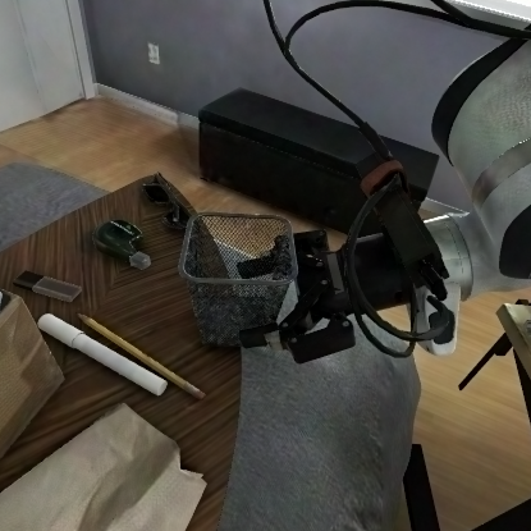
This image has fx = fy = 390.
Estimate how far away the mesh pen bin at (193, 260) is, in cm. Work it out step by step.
Actual span: about 13.5 cm
Edge pixels: (237, 213), (237, 346)
Span in pixels = 346 - 213 = 133 px
Depth = focal length * actual span / span in pixels = 390 * 13.5 / 133 = 39.6 cm
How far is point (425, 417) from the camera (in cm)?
140.9
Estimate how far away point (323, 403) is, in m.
0.890
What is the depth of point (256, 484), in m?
0.737
